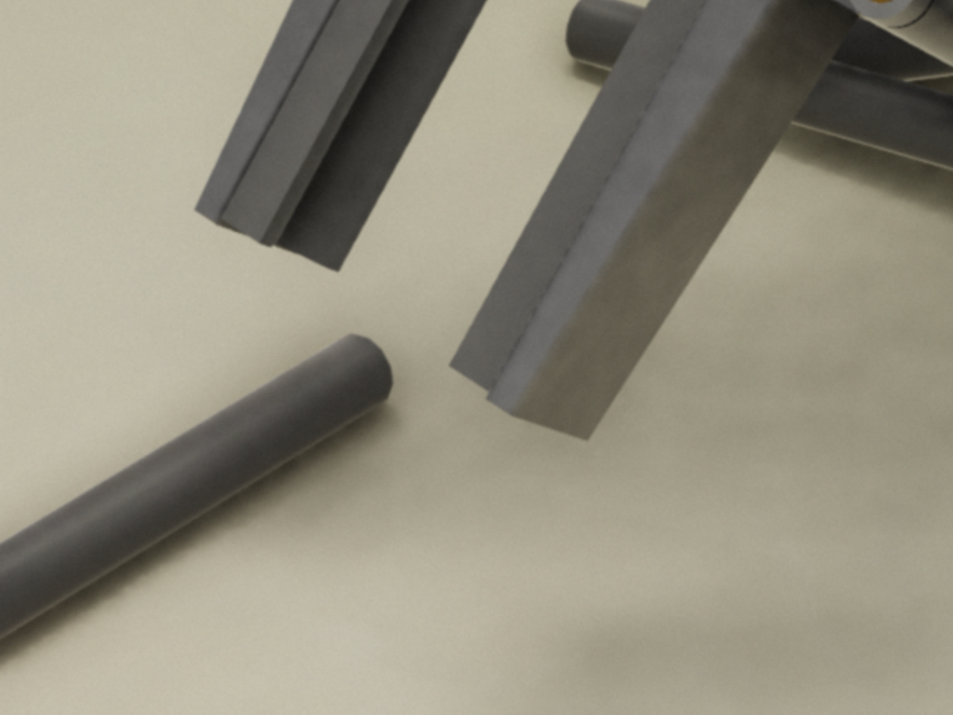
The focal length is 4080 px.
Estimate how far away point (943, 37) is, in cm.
50.1
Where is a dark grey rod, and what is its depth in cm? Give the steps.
Position in the image: (149, 485)
Edge pixels: (158, 447), (200, 515)
Apparent span = sqrt((200 - 158)^2 + (515 - 447)^2) = 80 px
Actual span ≈ 1.1 cm
Distance = focal length * actual span / apparent span = 4080 * 1.1 / 80 = 56.1 cm
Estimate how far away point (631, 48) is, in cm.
51.6
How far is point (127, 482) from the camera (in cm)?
55.2
